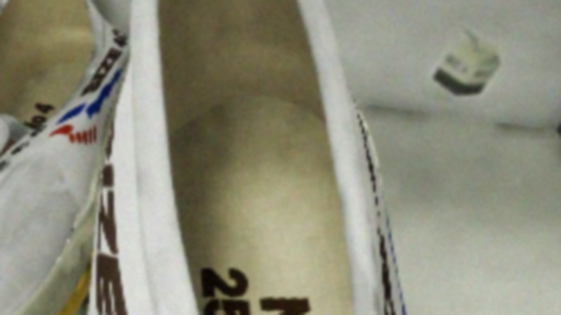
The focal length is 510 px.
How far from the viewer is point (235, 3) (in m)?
0.107

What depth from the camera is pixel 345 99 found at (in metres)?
0.075

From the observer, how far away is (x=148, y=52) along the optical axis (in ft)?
0.261

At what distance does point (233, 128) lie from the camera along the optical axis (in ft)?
0.443

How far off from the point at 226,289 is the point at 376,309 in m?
0.056

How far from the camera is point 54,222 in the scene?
19.1 cm

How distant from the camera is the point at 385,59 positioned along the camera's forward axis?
0.350 metres

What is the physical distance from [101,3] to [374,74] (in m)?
0.188

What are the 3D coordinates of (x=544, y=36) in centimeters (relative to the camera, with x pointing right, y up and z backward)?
(16.7, 7.6, -33.5)

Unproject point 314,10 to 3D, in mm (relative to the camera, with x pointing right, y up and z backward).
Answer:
(5, 21, -74)

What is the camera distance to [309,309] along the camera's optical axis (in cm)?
11.8

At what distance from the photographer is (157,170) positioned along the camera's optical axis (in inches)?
3.11

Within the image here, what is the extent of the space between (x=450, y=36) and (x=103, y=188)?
29.7 cm

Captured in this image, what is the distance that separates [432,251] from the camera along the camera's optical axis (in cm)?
26.0

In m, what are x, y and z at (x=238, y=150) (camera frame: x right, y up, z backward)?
(-0.011, 0.001, -0.133)
